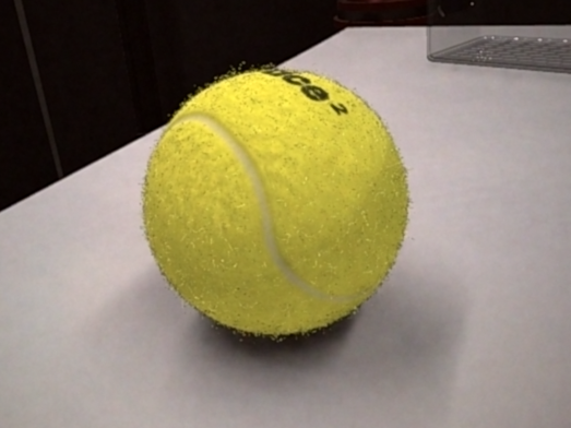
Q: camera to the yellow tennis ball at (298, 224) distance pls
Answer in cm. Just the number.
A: 11.6
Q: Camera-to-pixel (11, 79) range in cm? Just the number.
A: 197.4
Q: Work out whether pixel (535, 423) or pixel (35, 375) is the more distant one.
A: pixel (35, 375)
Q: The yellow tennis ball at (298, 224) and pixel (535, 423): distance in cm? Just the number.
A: 6.5
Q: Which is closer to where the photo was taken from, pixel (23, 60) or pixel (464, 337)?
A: pixel (464, 337)
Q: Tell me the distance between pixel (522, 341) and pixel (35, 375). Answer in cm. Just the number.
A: 12.2
